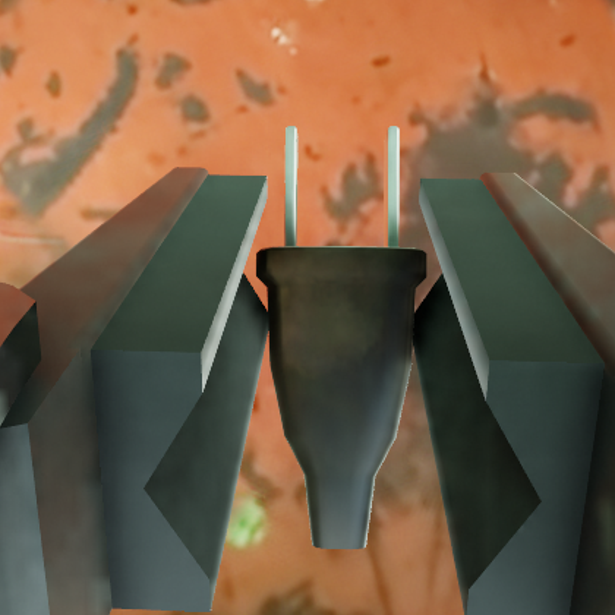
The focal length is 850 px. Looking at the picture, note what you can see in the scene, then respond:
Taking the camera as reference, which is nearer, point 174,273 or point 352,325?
point 174,273

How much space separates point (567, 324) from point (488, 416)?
16mm

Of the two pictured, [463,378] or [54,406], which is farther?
[463,378]

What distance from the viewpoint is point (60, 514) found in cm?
5.2

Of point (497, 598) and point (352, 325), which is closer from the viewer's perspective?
point (497, 598)

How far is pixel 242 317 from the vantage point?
4.00 inches

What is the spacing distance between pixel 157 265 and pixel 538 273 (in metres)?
0.033

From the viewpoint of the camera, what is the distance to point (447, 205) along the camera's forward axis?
9.3 cm

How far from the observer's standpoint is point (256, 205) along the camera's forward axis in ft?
0.308

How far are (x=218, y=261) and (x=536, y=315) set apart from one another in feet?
0.091

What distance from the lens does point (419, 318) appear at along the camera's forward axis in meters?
0.109

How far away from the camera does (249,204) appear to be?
0.093m

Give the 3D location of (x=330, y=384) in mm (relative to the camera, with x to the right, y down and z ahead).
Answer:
(3, 9, 105)

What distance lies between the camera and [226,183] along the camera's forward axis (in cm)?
10.2

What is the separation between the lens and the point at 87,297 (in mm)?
63

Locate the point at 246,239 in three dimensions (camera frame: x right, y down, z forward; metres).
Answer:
(-0.006, -0.007, 0.084)
